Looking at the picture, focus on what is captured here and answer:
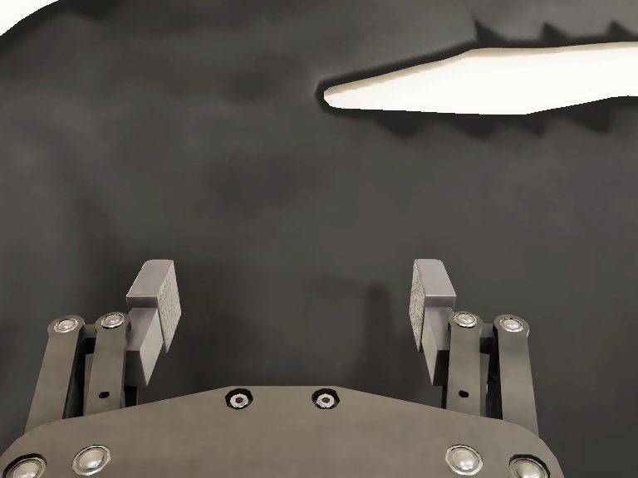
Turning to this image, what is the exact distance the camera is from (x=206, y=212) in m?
0.204

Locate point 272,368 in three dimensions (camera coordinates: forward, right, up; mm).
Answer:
(196, -17, -45)

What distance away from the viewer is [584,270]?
0.666ft

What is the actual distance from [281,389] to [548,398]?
13.1 cm

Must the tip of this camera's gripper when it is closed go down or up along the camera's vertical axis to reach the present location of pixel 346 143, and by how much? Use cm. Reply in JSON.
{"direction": "up", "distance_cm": 5.0}

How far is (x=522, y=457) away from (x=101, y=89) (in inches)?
7.51

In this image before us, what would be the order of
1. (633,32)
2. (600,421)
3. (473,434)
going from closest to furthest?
(473,434)
(600,421)
(633,32)

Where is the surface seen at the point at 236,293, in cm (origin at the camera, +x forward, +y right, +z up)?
(20.0, -3.0, -2.0)

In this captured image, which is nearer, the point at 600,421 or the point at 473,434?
the point at 473,434

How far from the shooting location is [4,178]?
0.676ft

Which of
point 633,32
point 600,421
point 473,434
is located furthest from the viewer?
point 633,32

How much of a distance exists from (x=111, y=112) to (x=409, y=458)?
17.3 centimetres

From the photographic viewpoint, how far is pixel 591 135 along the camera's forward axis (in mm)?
210

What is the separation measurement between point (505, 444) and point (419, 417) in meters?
0.015

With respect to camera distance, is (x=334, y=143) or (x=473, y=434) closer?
(x=473, y=434)

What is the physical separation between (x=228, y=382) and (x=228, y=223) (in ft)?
0.186

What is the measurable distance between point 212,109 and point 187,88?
0.041ft

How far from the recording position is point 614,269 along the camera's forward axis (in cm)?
20.3

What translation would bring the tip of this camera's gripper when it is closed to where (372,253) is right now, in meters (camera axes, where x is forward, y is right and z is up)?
(0.050, 0.026, 0.009)

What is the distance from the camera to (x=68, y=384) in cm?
10.9

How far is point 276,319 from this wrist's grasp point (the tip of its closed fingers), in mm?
50

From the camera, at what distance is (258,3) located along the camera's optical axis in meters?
0.210

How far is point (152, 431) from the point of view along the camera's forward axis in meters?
0.095

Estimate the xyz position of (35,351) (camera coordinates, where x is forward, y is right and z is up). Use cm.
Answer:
(19.7, -10.0, -4.0)

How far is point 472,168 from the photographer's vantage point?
207mm

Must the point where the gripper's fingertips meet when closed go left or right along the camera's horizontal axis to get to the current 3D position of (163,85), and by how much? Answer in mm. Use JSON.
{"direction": "left", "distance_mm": 52}
